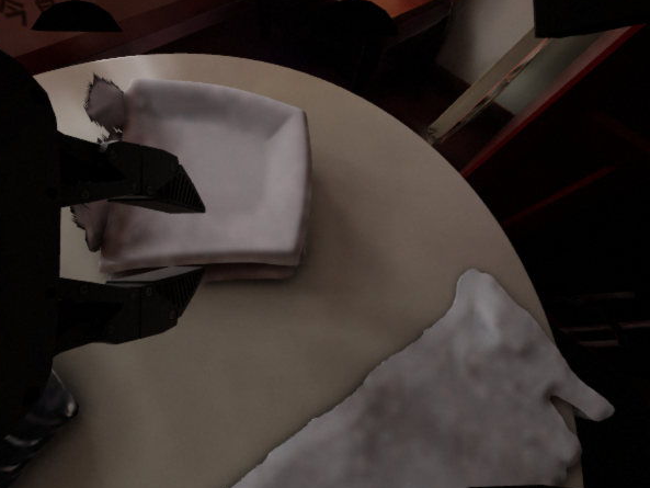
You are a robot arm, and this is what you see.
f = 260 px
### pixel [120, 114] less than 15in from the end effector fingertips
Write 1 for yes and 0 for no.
1

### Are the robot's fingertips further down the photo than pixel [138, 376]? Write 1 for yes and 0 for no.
0.

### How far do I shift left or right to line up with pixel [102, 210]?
4.1in to the left.

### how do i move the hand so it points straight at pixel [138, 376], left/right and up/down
2.4in to the left, 4.8in down.

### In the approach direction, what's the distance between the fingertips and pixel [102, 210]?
Approx. 1.9in.

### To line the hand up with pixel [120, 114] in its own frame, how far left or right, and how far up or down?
4.1in to the left, 5.1in up.

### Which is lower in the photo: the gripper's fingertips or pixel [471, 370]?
Pixel [471, 370].

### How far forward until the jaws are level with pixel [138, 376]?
Approx. 1.5in.

